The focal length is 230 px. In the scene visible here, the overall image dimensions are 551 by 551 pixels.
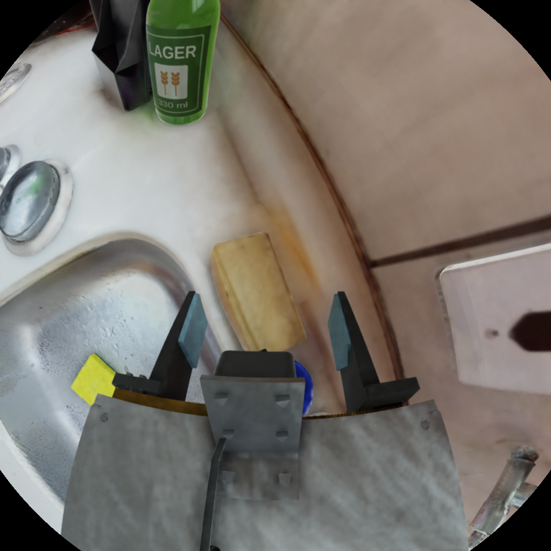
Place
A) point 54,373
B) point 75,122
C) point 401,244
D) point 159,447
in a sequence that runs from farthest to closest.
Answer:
point 54,373
point 75,122
point 401,244
point 159,447

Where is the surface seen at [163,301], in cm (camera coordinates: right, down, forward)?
(-15.9, 3.7, 30.2)

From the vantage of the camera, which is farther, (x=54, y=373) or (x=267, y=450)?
(x=54, y=373)

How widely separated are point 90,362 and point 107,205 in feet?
0.733

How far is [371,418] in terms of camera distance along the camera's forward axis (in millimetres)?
72

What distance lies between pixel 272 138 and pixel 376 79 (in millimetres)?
107

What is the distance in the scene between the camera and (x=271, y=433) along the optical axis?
0.059 meters

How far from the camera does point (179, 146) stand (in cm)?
20.2

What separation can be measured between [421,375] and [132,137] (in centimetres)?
35.6

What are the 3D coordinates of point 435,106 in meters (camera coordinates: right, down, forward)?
(0.079, -0.083, 0.073)

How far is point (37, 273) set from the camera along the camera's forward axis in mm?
146

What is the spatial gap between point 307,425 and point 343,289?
0.404 ft

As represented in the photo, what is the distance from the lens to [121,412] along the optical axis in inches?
2.73

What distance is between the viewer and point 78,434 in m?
0.217

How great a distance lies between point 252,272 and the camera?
0.552 ft

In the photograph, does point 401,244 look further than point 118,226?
No

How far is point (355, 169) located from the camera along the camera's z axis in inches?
5.57
